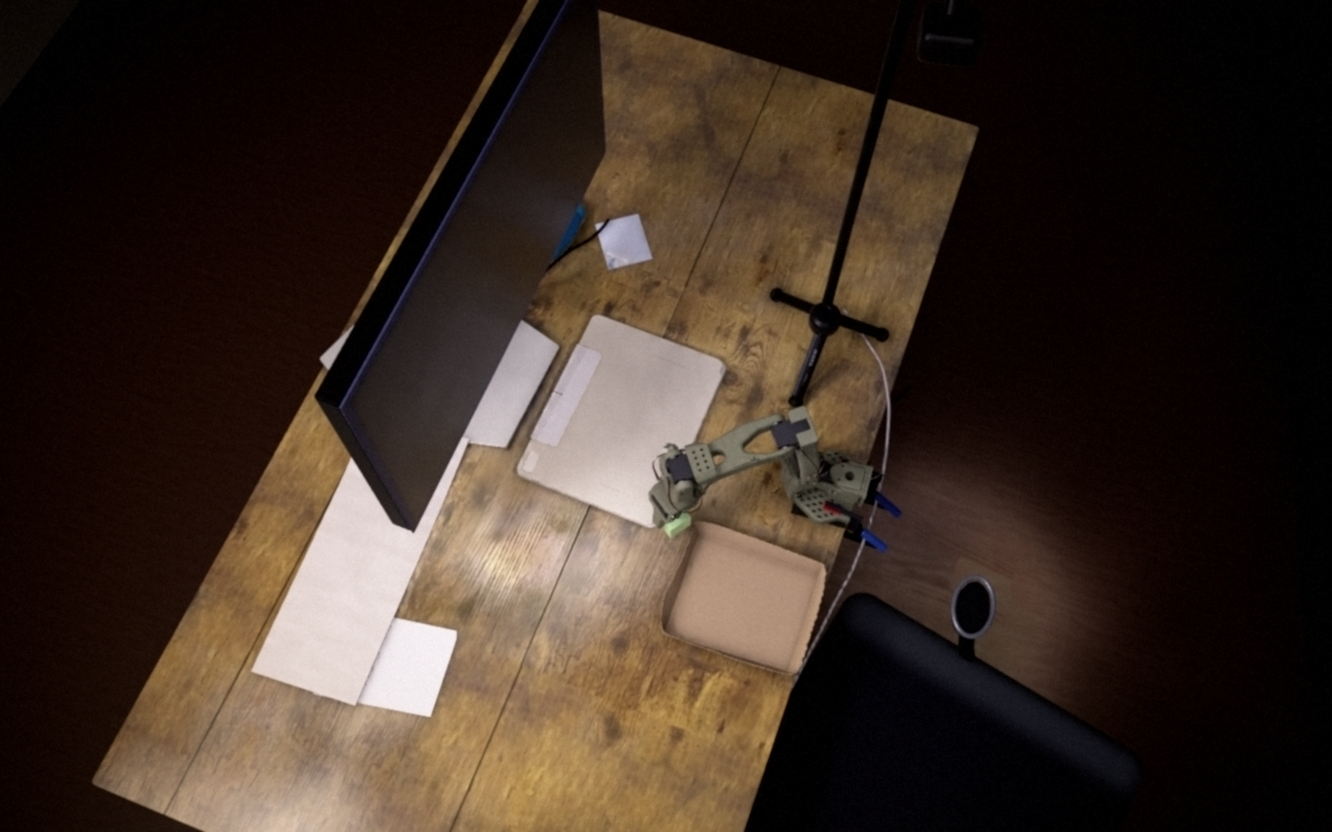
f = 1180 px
what is distance between the stand located at (829, 316) and the white paper located at (419, 675)
I need it in meters. Use a full sentence.

The stand located at (829, 316) and the white paper located at (419, 675) are 0.75 m apart.

What's the z-distance of the stand located at (829, 316) from the camera (meters)? Use a full sentence.

Measured from the camera, the stand located at (829, 316) is 1.67 m away.

Looking at the picture, what's the actual width of the cardboard tray located at (756, 622) (meters)? Use a full sentence.

The true width of the cardboard tray located at (756, 622) is 0.20 m.

How broad is the white paper located at (419, 675) (meters)? Use a full sentence.

The white paper located at (419, 675) measures 0.09 m across.

Which is nearest the camera out of the white paper located at (419, 675) and the black monitor located at (428, 347)? Use a full sentence.

From the camera's viewpoint, the closer of the white paper located at (419, 675) and the black monitor located at (428, 347) is the black monitor.

Estimate how far from the lens the cardboard tray located at (756, 622) is. I need it in meters. Use a full sentence.

The estimated depth of the cardboard tray located at (756, 622) from the camera is 1.60 m.

What's the straight distance from the cardboard tray located at (756, 622) over to the black monitor located at (428, 347) (meters)? Use a full sentence.

Measured in 3D, the distance from the cardboard tray located at (756, 622) to the black monitor located at (428, 347) is 0.60 m.

